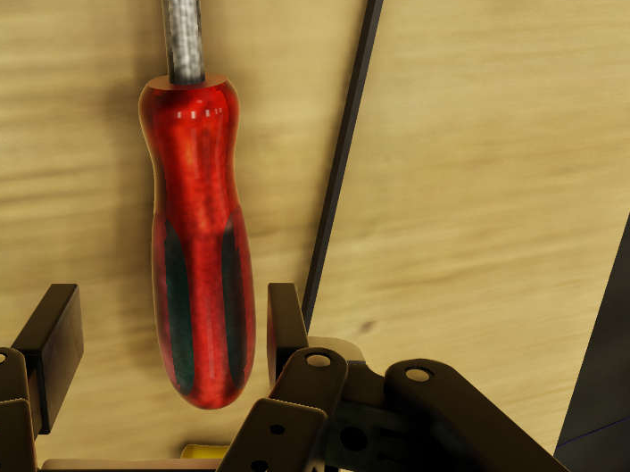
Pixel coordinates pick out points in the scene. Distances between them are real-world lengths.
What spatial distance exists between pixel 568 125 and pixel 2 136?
0.206 meters

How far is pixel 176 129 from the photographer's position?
0.532ft

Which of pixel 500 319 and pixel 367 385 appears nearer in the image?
pixel 367 385

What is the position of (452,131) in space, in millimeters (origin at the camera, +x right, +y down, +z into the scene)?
(48, -38, 235)

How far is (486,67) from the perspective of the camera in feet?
0.749

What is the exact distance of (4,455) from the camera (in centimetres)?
8.4

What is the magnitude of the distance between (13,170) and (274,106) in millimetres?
83

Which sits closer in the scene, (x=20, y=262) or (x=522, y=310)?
(x=20, y=262)

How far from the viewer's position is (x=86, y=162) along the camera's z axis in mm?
183

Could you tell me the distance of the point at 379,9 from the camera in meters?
0.195

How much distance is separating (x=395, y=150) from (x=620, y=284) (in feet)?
5.005

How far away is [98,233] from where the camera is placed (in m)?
0.194

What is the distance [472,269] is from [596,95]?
0.080 metres

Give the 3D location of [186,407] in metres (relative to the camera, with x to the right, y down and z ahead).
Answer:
(-0.051, 0.068, 0.241)

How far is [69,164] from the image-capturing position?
18.1 cm

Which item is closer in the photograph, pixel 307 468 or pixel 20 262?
pixel 307 468

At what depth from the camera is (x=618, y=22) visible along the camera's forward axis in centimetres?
24.3
